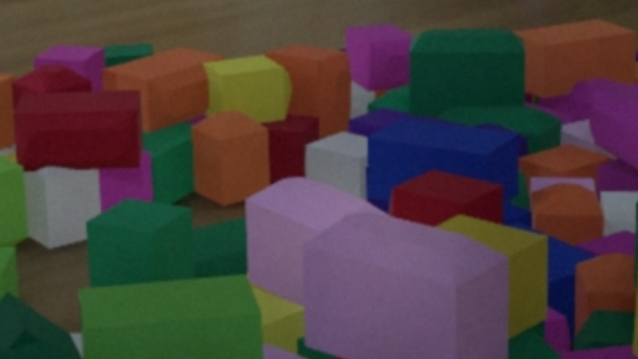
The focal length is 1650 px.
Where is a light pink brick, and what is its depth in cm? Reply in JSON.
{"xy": [417, 312], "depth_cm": 13.8}
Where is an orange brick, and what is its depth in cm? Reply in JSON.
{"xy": [182, 85], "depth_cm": 23.9}
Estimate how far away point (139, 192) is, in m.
0.223
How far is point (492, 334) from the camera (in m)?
0.140
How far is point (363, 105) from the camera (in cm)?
25.4
